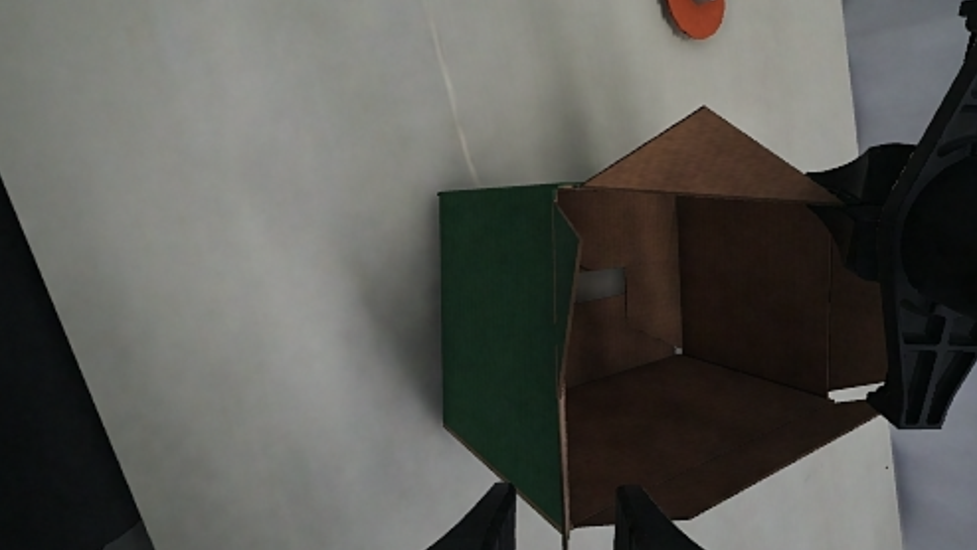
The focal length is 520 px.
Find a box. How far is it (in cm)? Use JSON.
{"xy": [803, 321], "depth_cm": 33.9}
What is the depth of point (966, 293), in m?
0.163
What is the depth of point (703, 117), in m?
0.182
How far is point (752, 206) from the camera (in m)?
0.368
